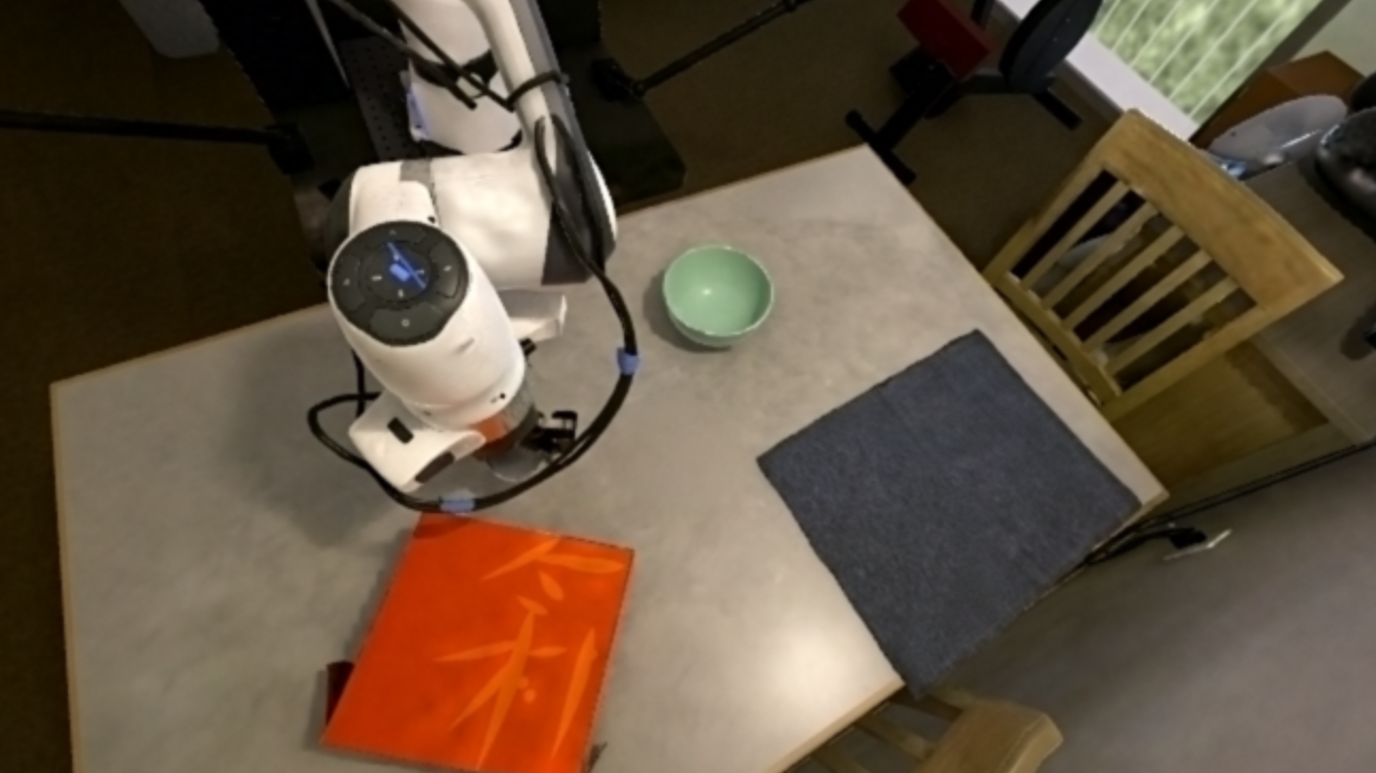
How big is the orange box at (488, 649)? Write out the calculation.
True span: about 21.6 cm
Endpoints: (371, 626), (608, 673)
Apparent span = sqrt((608 - 371)^2 + (673 - 626)^2) = 242 px
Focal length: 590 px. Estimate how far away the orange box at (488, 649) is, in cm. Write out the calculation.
Depth = focal length * true span / apparent span = 590 * 21.6 / 242 = 52.7 cm
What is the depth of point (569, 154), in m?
0.401
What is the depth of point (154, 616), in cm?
59.9
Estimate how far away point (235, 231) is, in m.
1.700
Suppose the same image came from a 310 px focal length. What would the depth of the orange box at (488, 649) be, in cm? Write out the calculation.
Depth = focal length * true span / apparent span = 310 * 21.6 / 242 = 27.7 cm
